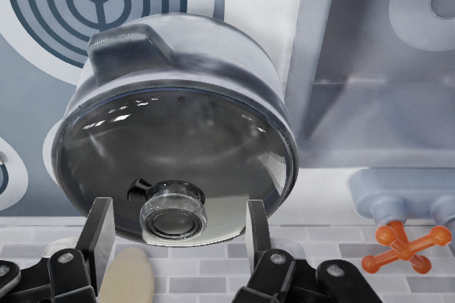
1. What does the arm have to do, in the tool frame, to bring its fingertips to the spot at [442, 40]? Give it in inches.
7.4 to the right, 2.2 up and 5.7 forward
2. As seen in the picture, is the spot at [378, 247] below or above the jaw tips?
below
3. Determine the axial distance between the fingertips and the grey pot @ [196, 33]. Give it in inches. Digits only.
1.4
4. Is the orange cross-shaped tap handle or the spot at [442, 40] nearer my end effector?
orange cross-shaped tap handle
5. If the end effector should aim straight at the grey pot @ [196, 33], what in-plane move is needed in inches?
0.3 to the right and 3.0 up
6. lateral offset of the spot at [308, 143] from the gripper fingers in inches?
3.3 to the right
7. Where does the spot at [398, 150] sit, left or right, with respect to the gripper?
right
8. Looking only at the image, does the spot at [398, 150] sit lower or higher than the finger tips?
higher
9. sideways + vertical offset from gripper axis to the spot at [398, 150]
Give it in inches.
5.7 to the right and 0.5 down
